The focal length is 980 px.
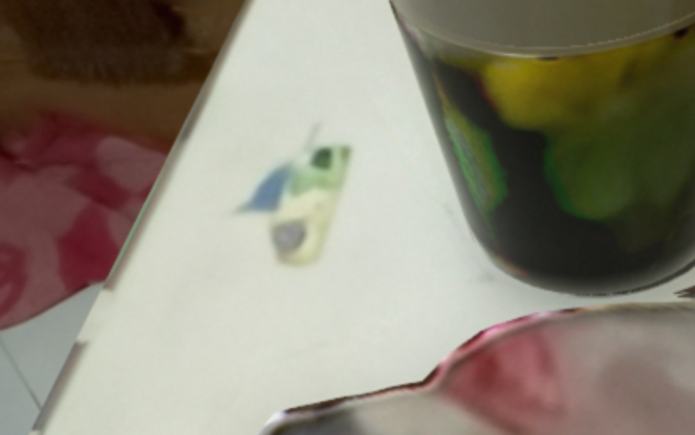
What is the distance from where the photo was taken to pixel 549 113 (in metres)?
0.15

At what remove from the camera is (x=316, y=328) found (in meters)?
0.20

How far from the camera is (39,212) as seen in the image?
4.063ft

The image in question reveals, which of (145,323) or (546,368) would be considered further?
(145,323)

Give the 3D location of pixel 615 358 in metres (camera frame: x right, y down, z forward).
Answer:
(0.038, 0.020, 0.135)

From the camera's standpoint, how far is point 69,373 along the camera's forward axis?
203 mm

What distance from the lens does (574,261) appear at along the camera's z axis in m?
0.17

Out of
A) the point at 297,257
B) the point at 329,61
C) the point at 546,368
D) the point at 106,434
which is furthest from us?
the point at 329,61

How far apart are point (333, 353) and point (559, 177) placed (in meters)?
0.06

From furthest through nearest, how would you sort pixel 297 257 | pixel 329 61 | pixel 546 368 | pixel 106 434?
pixel 329 61
pixel 297 257
pixel 106 434
pixel 546 368

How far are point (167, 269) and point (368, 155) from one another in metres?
0.05

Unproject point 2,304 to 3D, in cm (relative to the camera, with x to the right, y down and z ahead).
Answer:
(-37.8, 9.8, 113.4)

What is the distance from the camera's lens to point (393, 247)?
0.21 m

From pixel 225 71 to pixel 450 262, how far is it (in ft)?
0.33

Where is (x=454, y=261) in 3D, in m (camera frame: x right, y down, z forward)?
(0.022, 0.009, 0.200)

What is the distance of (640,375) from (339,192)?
0.10m

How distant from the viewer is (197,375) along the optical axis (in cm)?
19.5

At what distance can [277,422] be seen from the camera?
0.15 metres

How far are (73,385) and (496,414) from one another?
0.10 m

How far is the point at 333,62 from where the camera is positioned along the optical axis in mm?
260

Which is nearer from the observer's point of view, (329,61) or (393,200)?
(393,200)

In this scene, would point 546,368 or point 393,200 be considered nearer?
point 546,368

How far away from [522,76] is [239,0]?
95.9 cm
